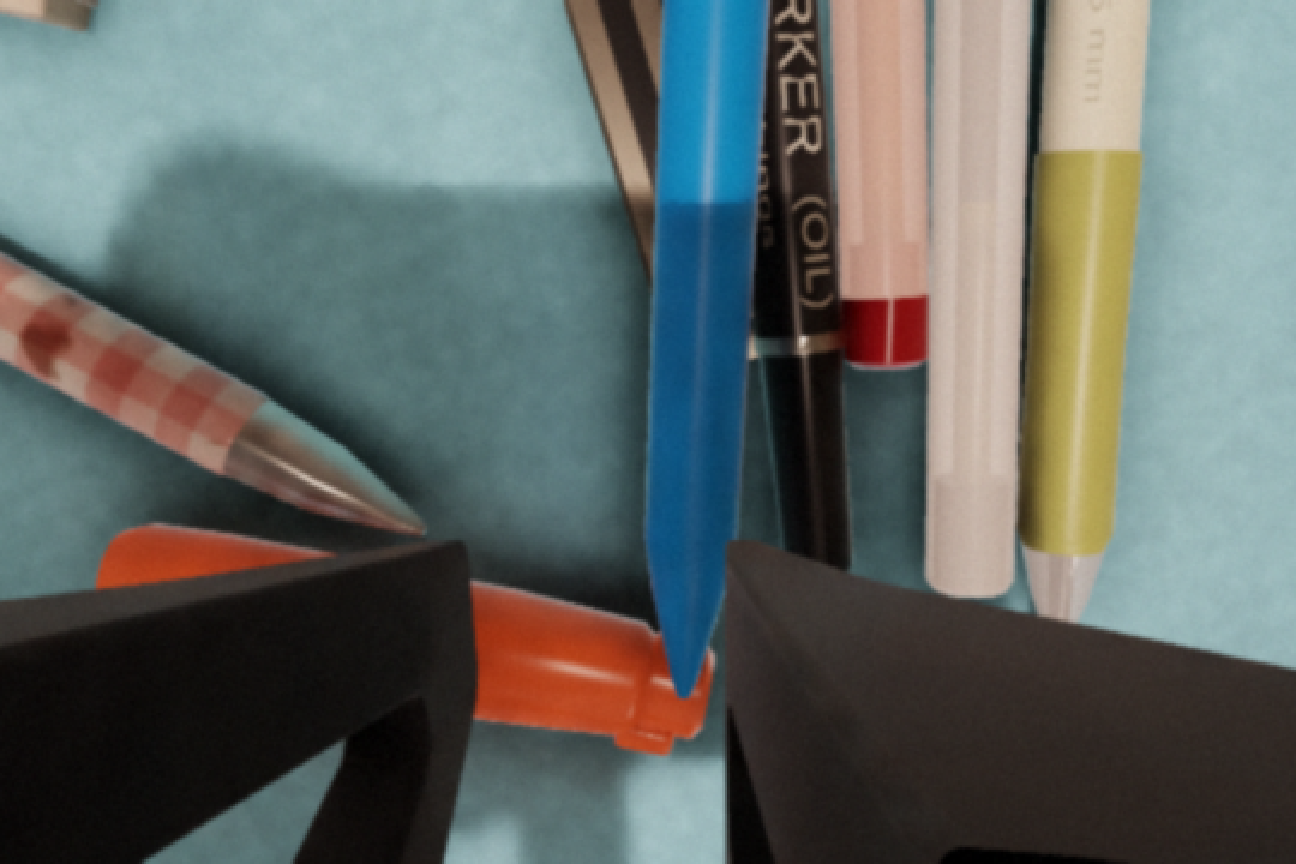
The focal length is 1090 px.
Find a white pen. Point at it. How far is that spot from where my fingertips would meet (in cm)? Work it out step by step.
Where the fingertips would meet: pixel (600, 614), depth ≈ 9.1 cm
White pen: pixel (982, 397), depth ≈ 12.2 cm
Forward = object depth - fingertip depth = 12.2 - 9.1 = 3.1 cm
Right of the fingertips ≈ 3.9 cm
Down from the fingertips ≈ -1.9 cm
Straight-line distance = √(forward² + right² + down²) = √(3.1² + 3.9² + (-1.9)²) = 5.3 cm
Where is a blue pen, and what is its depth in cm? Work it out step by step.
Position in the image: (711, 262)
Edge pixels: (650, 345), (748, 350)
Apparent span = √((748 - 650)² + (350 - 345)²) = 98 px
Real span ≈ 1.0 cm
Depth = focal length · real span / apparent span = 1090 · 1.0 / 98 = 11.1 cm
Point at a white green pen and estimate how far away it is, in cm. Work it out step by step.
Position in the image: (1071, 214)
Edge pixels: (1029, 306), (1127, 313)
Apparent span = √((1127 - 1029)² + (313 - 306)²) = 98 px
Real span ≈ 1.1 cm
Depth = focal length · real span / apparent span = 1090 · 1.1 / 98 = 12.2 cm
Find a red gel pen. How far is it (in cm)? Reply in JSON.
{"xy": [891, 49], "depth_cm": 11.6}
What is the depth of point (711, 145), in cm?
10.8
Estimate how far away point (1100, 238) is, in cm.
11.8
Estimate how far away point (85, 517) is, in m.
0.136
